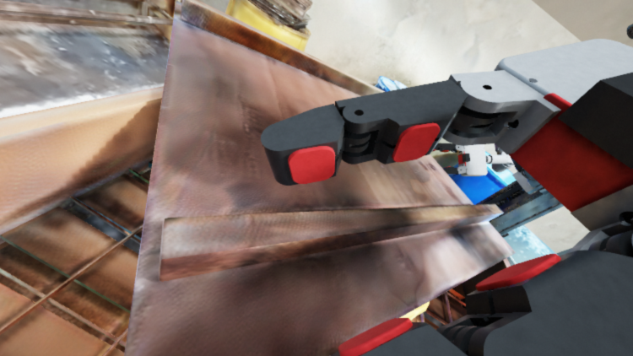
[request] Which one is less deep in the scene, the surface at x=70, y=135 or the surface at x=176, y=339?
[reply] The surface at x=176, y=339.
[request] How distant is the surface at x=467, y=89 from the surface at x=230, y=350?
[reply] 8.4 in.
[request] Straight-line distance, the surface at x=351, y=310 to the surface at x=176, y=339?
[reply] 4.1 in.
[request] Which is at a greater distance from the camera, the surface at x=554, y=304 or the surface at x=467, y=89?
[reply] The surface at x=467, y=89.
